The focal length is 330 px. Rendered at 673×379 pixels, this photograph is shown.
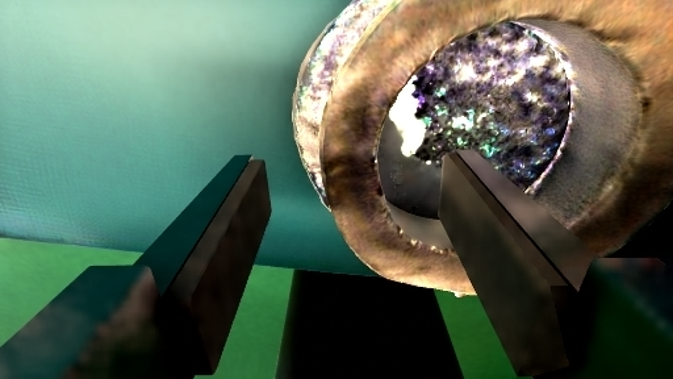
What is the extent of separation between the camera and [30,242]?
1073 millimetres

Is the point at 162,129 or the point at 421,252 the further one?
the point at 162,129

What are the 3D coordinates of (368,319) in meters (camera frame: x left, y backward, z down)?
(-0.030, -0.308, 0.121)

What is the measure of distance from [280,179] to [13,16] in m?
0.103

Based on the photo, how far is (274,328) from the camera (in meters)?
1.246

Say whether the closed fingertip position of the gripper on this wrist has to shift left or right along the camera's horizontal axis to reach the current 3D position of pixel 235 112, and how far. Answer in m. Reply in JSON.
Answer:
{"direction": "left", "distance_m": 0.042}

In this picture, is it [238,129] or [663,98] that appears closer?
[663,98]

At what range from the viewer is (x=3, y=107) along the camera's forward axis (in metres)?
0.123

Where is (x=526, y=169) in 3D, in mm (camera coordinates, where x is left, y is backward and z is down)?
(-68, -118, -7)

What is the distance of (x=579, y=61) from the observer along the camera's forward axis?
0.092 meters

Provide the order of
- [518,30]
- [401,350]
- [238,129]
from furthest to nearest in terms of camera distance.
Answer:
[401,350] → [238,129] → [518,30]

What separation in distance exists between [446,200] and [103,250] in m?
1.301

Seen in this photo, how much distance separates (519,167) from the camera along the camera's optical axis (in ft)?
0.383

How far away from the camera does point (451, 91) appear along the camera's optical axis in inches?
4.18

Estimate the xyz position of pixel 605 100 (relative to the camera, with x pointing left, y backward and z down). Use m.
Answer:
(-0.074, -0.091, -0.025)

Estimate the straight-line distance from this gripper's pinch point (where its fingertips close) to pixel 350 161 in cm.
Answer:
0.9

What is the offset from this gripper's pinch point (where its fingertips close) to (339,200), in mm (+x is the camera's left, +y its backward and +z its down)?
(3, -11, 4)

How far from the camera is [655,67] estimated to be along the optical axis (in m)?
0.073

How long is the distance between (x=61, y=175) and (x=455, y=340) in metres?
1.394

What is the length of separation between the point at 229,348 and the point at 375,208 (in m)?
1.428

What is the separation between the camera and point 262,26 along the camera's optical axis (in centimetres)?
11.0

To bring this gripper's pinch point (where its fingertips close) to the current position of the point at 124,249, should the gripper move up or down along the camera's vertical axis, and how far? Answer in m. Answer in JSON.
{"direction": "down", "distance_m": 0.029}

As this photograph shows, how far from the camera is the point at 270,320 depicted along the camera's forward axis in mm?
1227

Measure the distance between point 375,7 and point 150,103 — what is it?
0.284ft

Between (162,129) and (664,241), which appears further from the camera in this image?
(162,129)

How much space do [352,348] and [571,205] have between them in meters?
0.228

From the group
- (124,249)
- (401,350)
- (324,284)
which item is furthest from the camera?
(324,284)
